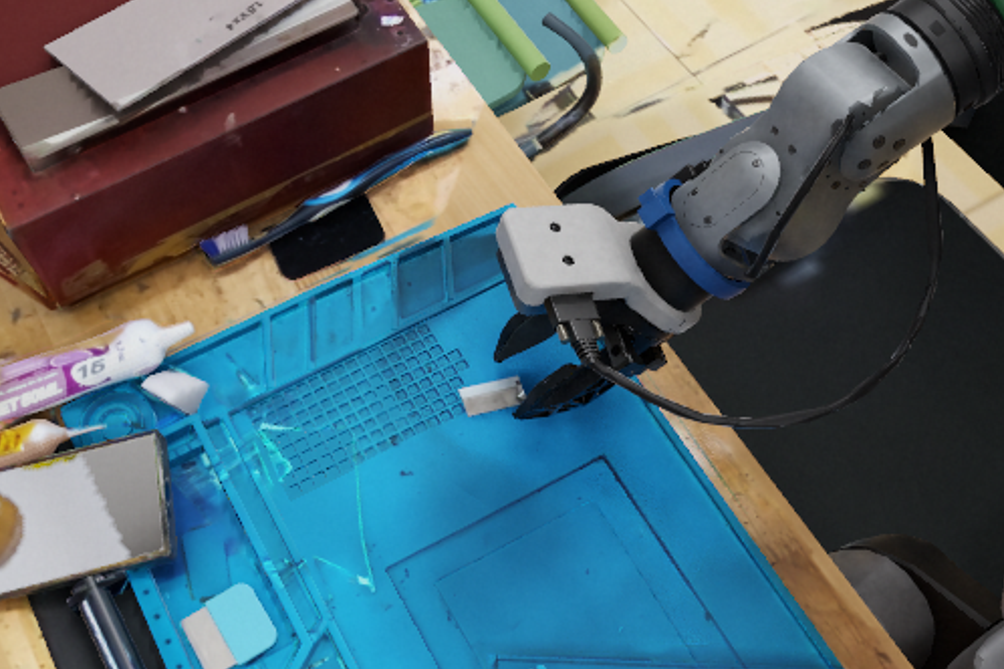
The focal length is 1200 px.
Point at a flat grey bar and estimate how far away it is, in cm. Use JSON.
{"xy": [69, 129], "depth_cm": 66.2}
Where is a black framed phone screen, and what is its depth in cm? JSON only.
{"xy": [89, 498], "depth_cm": 64.9}
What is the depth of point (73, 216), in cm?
66.5
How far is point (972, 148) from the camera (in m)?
1.134
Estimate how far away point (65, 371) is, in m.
0.679
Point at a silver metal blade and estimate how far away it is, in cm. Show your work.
Pixel: (513, 391)
Endpoints: (463, 403), (523, 388)
Size in the image = sqrt((523 - 463)^2 + (403 - 388)^2) = 62 px
True size: about 3.5 cm
Depth = focal length * true size / size in the image = 1200 * 3.5 / 62 = 67.7 cm
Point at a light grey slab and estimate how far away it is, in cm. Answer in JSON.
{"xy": [196, 3], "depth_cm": 70.2}
